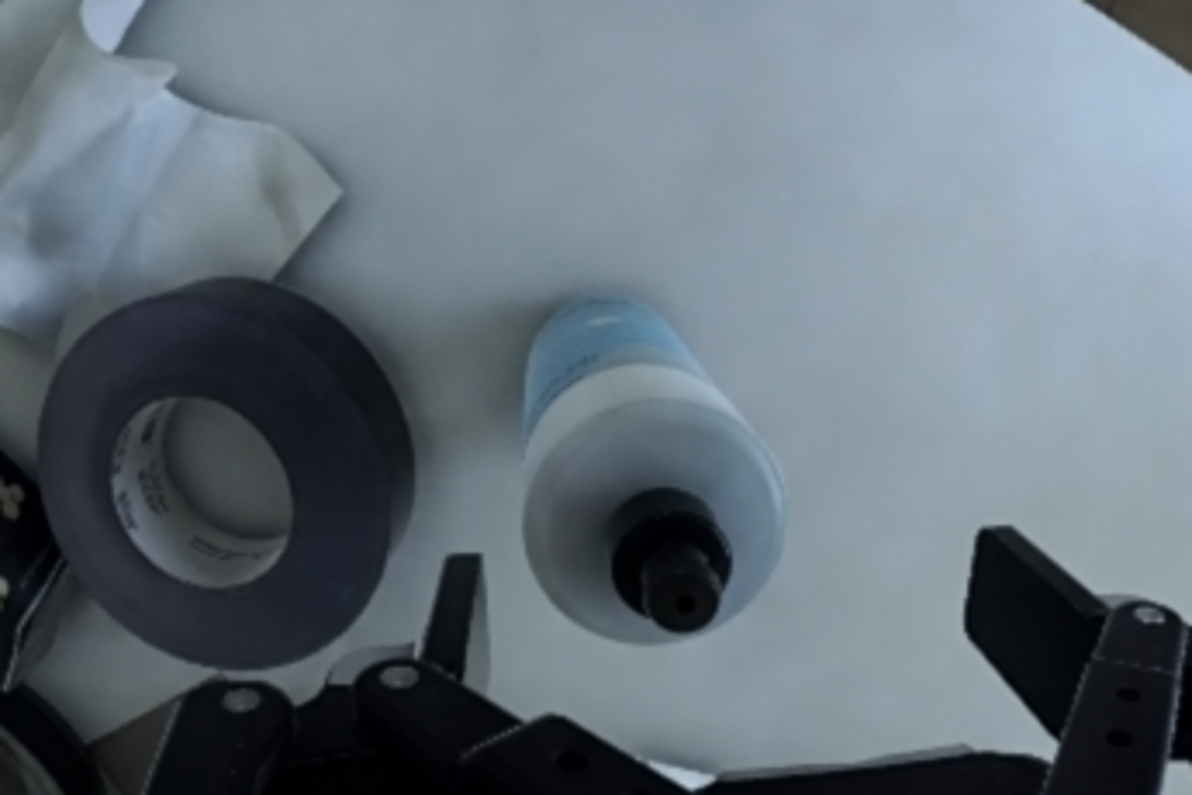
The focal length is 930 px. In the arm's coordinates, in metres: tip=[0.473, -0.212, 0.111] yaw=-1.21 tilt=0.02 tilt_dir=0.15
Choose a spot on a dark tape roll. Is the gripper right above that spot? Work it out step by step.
Dark tape roll: pixel (112, 544)
Spot straight below the gripper: (704, 519)
Error right in the picture ≈ -0.206 m
Error up in the picture ≈ -0.067 m
Picture right, in the arm's axes = (cos(yaw), sin(yaw)) = (cos(-1.21), sin(-1.21)) = (0.353, -0.936)
Picture up, in the arm's axes = (-sin(yaw), cos(yaw)) = (0.936, 0.353)
Move = error right × picture right + error up × picture up = -0.206 × (0.353, -0.936) + (-0.067) × (0.936, 0.353) = (-0.135, 0.169) m
Target = tip + move = (0.473, -0.212) + (-0.135, 0.169) = (0.338, -0.043) m
Distance to move = √((-0.135)² + 0.169²) = 0.216 m
Lined up (within 0.02 m)? 0.216 ≥ 0.02, so no
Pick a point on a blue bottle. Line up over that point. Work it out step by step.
Blue bottle: pixel (592, 413)
Spot straight below the gripper: (704, 519)
Error right in the picture ≈ -0.022 m
Error up in the picture ≈ 0.017 m
Picture right, in the arm's axes = (cos(yaw), sin(yaw)) = (cos(-1.21), sin(-1.21)) = (0.353, -0.936)
Picture up, in the arm's axes = (-sin(yaw), cos(yaw)) = (0.936, 0.353)
Move = error right × picture right + error up × picture up = -0.022 × (0.353, -0.936) + 0.017 × (0.936, 0.353) = (0.008, 0.027) m
Target = tip + move = (0.473, -0.212) + (0.008, 0.027) = (0.481, -0.185) m
Distance to move = √(0.008² + 0.027²) = 0.028 m
Lined up before the move (within 0.02 m)? 0.028 ≥ 0.02, so no
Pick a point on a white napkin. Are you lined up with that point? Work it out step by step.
White napkin: pixel (136, 202)
Spot straight below the gripper: (704, 519)
Error right in the picture ≈ -0.200 m
Error up in the picture ≈ 0.065 m
Picture right, in the arm's axes = (cos(yaw), sin(yaw)) = (cos(-1.21), sin(-1.21)) = (0.353, -0.936)
Picture up, in the arm's axes = (-sin(yaw), cos(yaw)) = (0.936, 0.353)
Move = error right × picture right + error up × picture up = -0.200 × (0.353, -0.936) + 0.065 × (0.936, 0.353) = (-0.010, 0.210) m
Target = tip + move = (0.473, -0.212) + (-0.010, 0.210) = (0.463, -0.002) m
Distance to move = √((-0.010)² + 0.210²) = 0.210 m
Lined up (within 0.02 m)? 0.210 ≥ 0.02, so no
